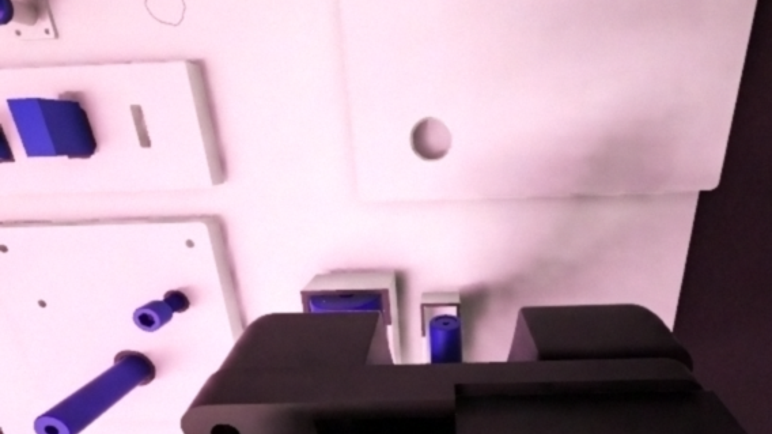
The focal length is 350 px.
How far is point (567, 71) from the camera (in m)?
0.134
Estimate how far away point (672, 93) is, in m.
0.135
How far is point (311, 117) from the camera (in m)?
0.154
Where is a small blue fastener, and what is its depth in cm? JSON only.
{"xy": [158, 316], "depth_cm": 15.5}
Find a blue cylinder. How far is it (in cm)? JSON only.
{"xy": [110, 385], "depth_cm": 16.5}
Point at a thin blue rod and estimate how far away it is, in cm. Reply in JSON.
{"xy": [441, 343], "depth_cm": 14.4}
